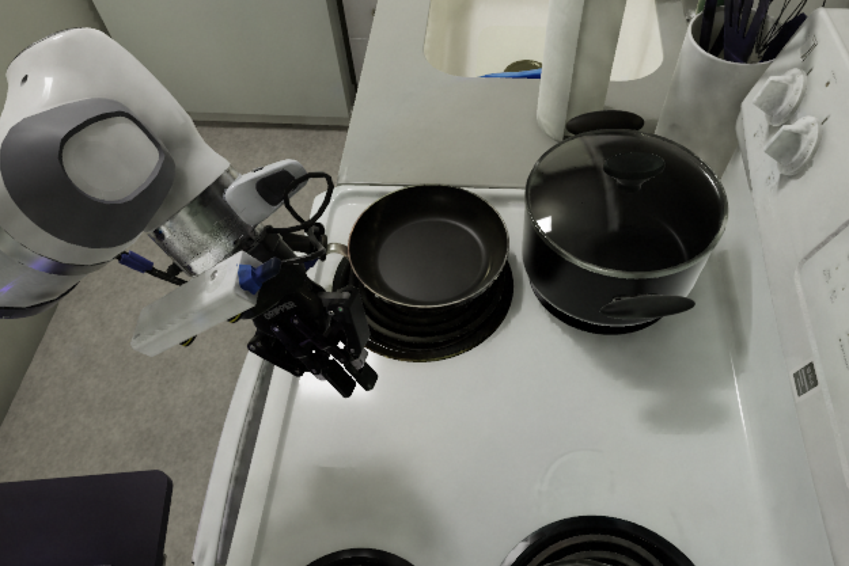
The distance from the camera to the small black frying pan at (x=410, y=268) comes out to 79.8 centimeters.
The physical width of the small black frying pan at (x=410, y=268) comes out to 19.9 centimeters.
